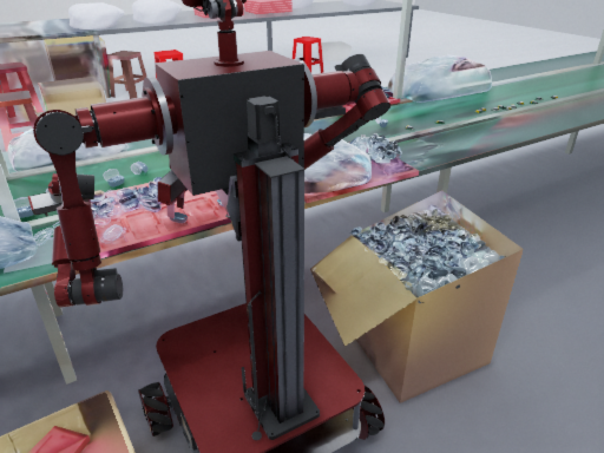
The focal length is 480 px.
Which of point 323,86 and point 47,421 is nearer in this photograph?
point 323,86

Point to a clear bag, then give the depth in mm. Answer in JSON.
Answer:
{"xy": [445, 72], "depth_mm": 2823}

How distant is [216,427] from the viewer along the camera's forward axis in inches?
54.70

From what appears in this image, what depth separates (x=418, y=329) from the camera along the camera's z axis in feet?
5.517

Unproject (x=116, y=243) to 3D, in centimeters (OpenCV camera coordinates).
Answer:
(-58.7, 5.4, 150.8)

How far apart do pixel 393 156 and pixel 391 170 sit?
0.113 metres

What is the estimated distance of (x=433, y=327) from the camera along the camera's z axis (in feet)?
5.635

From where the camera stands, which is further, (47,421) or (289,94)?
(47,421)

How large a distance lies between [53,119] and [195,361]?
95.4 cm

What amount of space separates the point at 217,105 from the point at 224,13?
201 millimetres

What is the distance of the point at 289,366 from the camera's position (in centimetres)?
128.6

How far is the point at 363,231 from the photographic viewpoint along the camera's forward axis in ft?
6.446

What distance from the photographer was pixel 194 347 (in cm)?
166.1

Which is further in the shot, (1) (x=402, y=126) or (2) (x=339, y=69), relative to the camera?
(1) (x=402, y=126)

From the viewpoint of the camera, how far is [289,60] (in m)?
1.147

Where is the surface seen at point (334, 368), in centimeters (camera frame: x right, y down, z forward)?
(10.7, 47.1, 158.0)

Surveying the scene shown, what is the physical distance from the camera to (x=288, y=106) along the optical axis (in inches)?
45.24

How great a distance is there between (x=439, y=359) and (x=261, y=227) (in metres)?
1.090
